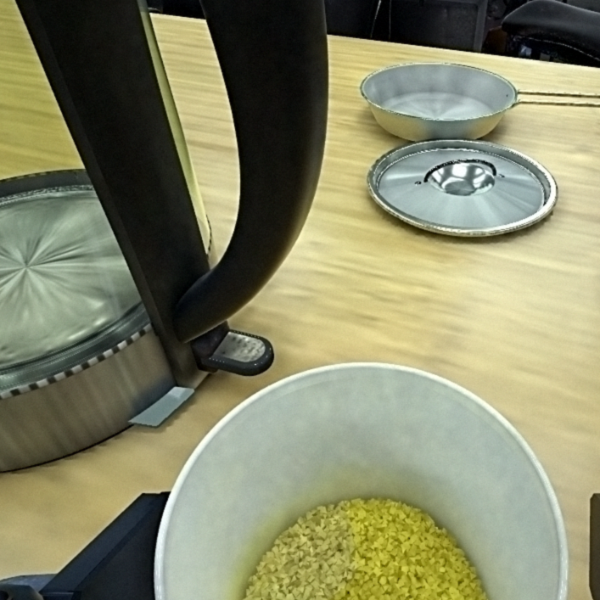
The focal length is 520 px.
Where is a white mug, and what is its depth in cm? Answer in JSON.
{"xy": [374, 441], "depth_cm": 13.8}
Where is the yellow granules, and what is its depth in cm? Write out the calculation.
Pixel: (430, 587)
Edges: (403, 582), (481, 582)
Apparent size = 481 - 403 = 78 px
Real size ≈ 2.0 cm
Depth = focal length · real size / apparent size = 520 · 2.0 / 78 = 13.3 cm
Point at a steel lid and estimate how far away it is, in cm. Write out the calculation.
Pixel: (434, 193)
Edges: (366, 181), (558, 193)
Apparent size = √((558 - 366)² + (193 - 181)²) = 192 px
Real size ≈ 12.0 cm
Depth = focal length · real size / apparent size = 520 · 12.0 / 192 = 32.5 cm
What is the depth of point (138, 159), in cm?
15.7
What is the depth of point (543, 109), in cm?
44.5
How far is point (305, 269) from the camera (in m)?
0.280
